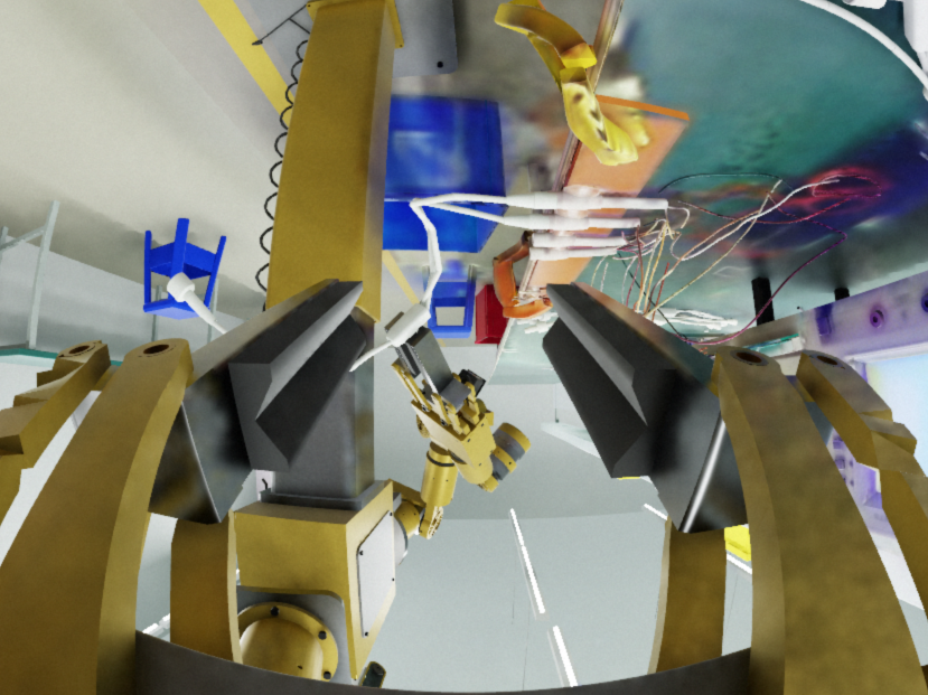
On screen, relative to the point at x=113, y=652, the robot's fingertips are higher.
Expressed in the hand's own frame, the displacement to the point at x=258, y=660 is 18.4 cm to the left, 34.7 cm down and 5.0 cm forward.
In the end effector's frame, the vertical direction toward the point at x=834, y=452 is down.
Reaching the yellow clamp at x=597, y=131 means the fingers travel 6.2 cm to the right, 6.9 cm up and 6.0 cm forward.
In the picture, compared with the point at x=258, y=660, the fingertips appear higher.
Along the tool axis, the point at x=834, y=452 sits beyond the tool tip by 6.0 cm.
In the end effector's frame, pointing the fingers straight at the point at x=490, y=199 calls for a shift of 2.3 cm to the right and 3.6 cm up.
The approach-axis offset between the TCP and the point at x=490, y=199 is 16.5 cm.
